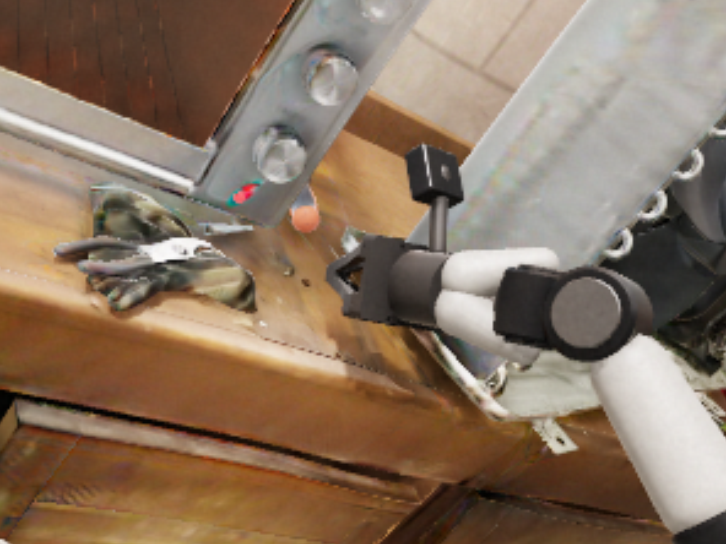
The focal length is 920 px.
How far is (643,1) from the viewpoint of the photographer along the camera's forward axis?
76.7 cm

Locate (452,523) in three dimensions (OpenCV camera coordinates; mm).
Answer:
(96, 272, 975)

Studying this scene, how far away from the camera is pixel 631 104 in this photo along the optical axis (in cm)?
76.5

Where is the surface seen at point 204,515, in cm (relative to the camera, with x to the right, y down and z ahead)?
(-14.5, 22.4, 82.4)

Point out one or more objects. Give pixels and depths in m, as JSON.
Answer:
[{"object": "grey handled pliers", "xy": [185, 246], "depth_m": 0.750}]

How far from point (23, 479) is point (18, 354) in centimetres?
12.5

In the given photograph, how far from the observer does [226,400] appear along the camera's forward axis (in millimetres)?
744

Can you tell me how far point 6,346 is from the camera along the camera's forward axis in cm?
63.1

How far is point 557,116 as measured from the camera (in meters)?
0.805

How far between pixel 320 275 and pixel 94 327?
0.941 feet

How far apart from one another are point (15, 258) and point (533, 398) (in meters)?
0.514

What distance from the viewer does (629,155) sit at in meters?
0.762

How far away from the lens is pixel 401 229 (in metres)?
1.097

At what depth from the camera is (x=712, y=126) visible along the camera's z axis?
0.721m
